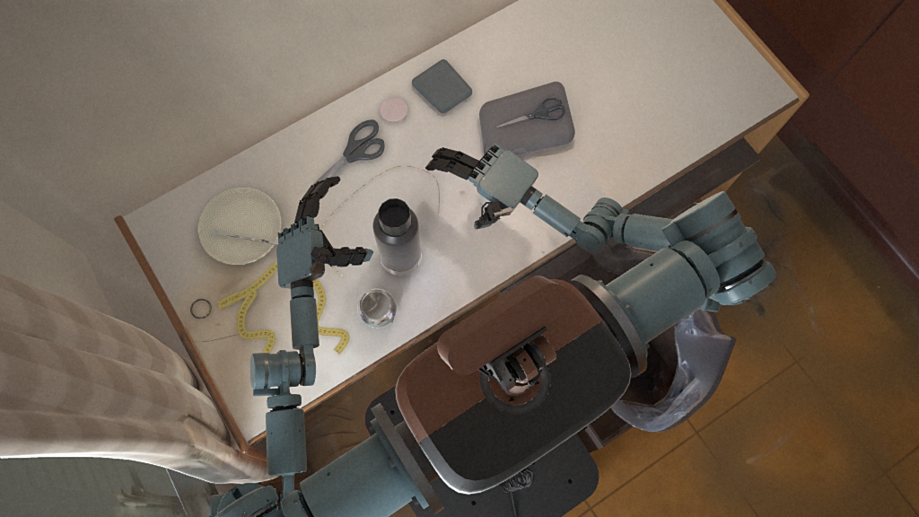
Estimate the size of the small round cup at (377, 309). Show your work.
Actual size ≈ 8.3 cm
Edges: (370, 290), (383, 326)
Apparent size = √((383 - 370)² + (326 - 290)²) = 38 px
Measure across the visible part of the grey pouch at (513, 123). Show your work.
Actual size ≈ 21.5 cm
Edges: (481, 132), (569, 110)
Apparent size = √((569 - 481)² + (132 - 110)²) = 91 px
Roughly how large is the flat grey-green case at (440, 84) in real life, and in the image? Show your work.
Actual size ≈ 12.0 cm
Edges: (426, 69), (457, 104)
Apparent size = √((457 - 426)² + (104 - 69)²) = 47 px
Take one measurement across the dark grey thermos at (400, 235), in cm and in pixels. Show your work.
Actual size ≈ 9.1 cm
Edges: (376, 242), (418, 231)
Apparent size = √((418 - 376)² + (242 - 231)²) = 43 px
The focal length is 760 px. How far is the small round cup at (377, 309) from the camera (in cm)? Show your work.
Depth = focal length × actual size / apparent size = 760 × 8.3 / 38 = 166.0 cm
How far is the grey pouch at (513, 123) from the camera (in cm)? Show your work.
Depth = focal length × actual size / apparent size = 760 × 21.5 / 91 = 179.6 cm
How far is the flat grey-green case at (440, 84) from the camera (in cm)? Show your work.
Depth = focal length × actual size / apparent size = 760 × 12.0 / 47 = 194.0 cm
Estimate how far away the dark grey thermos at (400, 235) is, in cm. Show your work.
Depth = focal length × actual size / apparent size = 760 × 9.1 / 43 = 160.8 cm
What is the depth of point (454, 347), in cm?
82.8
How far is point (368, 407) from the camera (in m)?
2.048
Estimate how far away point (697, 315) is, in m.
2.009
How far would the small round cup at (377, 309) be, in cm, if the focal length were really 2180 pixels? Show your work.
Depth = focal length × actual size / apparent size = 2180 × 8.3 / 38 = 476.2 cm
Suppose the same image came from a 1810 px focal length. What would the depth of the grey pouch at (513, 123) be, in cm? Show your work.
Depth = focal length × actual size / apparent size = 1810 × 21.5 / 91 = 427.6 cm
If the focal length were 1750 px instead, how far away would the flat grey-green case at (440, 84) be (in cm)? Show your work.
Depth = focal length × actual size / apparent size = 1750 × 12.0 / 47 = 446.8 cm
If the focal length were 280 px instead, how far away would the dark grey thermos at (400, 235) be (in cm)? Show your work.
Depth = focal length × actual size / apparent size = 280 × 9.1 / 43 = 59.3 cm
